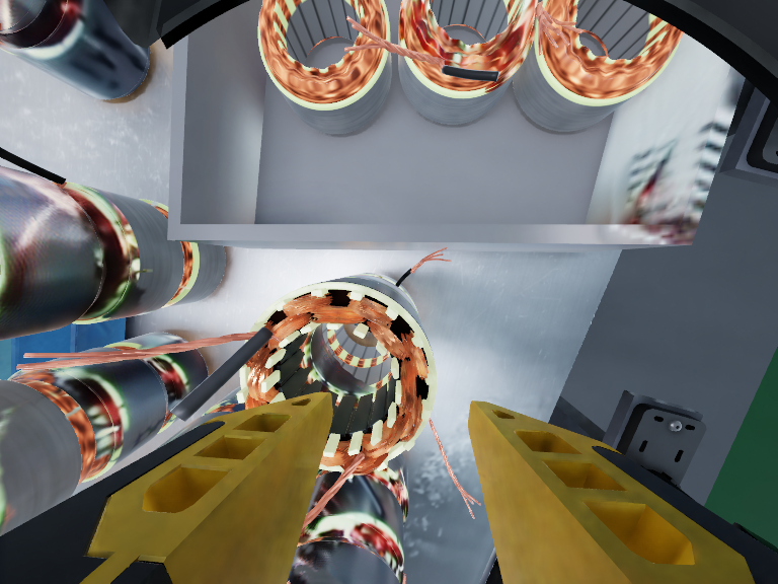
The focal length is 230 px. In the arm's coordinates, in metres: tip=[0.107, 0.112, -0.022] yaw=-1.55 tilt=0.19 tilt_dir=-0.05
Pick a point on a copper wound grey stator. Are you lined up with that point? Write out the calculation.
Copper wound grey stator: pixel (372, 443)
Where the gripper would land: (398, 376)
Error right in the picture ≈ -0.013 m
Error up in the picture ≈ -0.037 m
Picture right, in the arm's axes = (cos(yaw), sin(yaw)) = (cos(-1.55), sin(-1.55)) = (0.021, -1.000)
Picture up, in the arm's axes = (-sin(yaw), cos(yaw)) = (1.000, 0.021)
Move = error right · picture right + error up · picture up = -0.013 · (0.021, -1.000) + (-0.037) · (1.000, 0.021) = (-0.037, 0.012) m
Goal = tip + move = (0.107, 0.112) + (-0.037, 0.012) = (0.070, 0.124) m
Length of the move = √((-0.037)² + 0.012²) = 0.039 m
Lined up (within 0.02 m)? 0.039 ≥ 0.02, so no
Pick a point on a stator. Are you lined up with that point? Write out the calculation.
Stator: pixel (449, 87)
Where the gripper would land: (398, 376)
Error right in the picture ≈ 0.038 m
Error up in the picture ≈ 0.204 m
Picture right, in the arm's axes = (cos(yaw), sin(yaw)) = (cos(-1.55), sin(-1.55)) = (0.021, -1.000)
Picture up, in the arm's axes = (-sin(yaw), cos(yaw)) = (1.000, 0.021)
Move = error right · picture right + error up · picture up = 0.038 · (0.021, -1.000) + 0.204 · (1.000, 0.021) = (0.205, -0.034) m
Goal = tip + move = (0.107, 0.112) + (0.205, -0.034) = (0.312, 0.078) m
Length of the move = √(0.205² + (-0.034)²) = 0.208 m
Lined up (within 0.02 m)? 0.208 ≥ 0.02, so no
